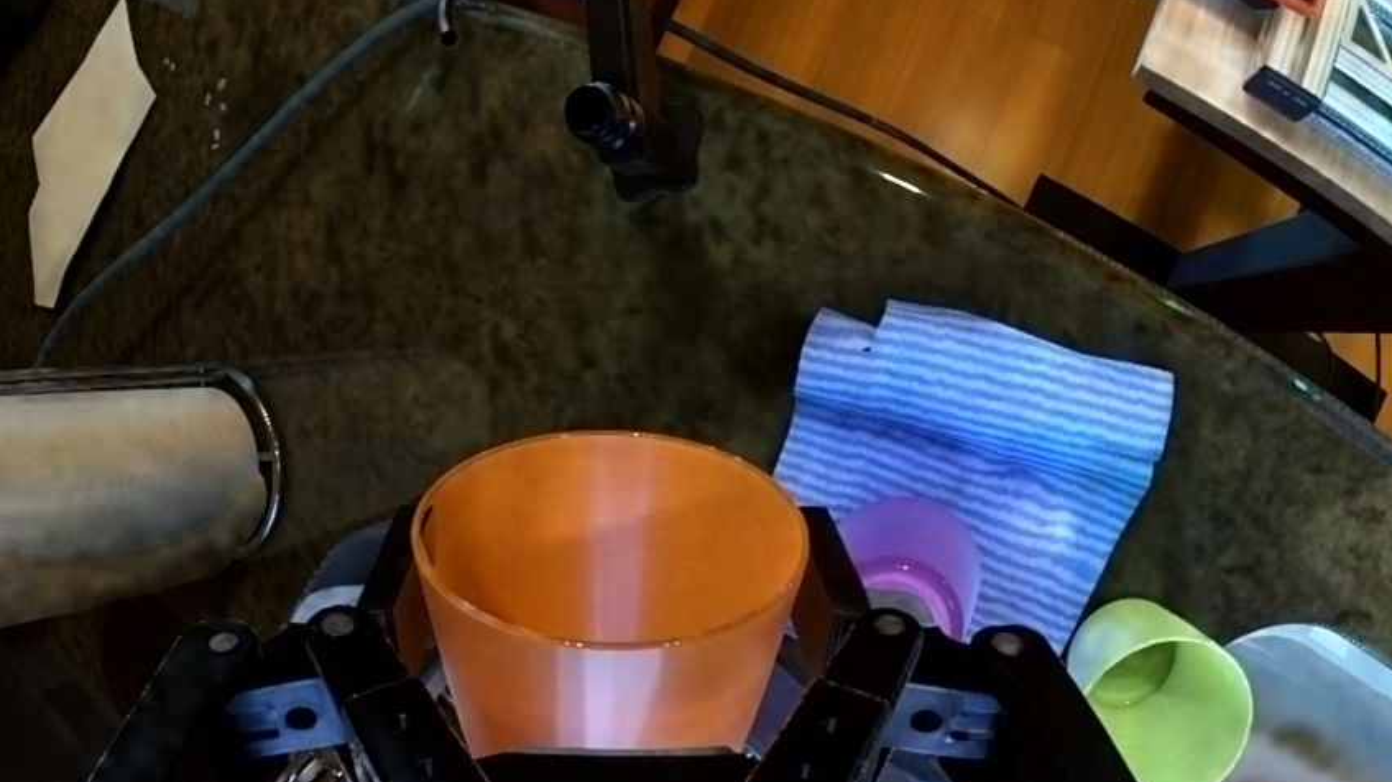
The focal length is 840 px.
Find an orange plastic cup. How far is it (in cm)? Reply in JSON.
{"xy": [539, 552], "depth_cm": 20.0}
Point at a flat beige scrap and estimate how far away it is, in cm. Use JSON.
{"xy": [109, 125], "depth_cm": 55.1}
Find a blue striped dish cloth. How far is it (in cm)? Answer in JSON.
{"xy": [888, 404], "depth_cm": 33.2}
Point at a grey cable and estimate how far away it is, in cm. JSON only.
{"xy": [375, 35], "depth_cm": 42.3}
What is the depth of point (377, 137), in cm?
45.7
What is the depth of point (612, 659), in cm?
12.7
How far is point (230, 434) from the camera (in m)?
0.487
